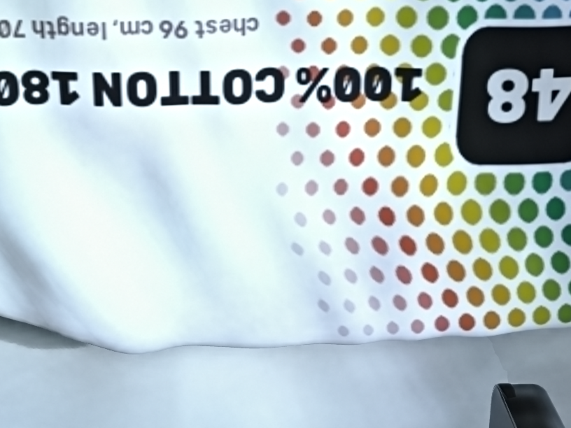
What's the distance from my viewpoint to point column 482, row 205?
About 0.281 metres
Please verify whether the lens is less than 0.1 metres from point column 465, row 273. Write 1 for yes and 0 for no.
0
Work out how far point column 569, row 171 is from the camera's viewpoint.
About 0.280 metres
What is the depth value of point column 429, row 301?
About 0.291 metres
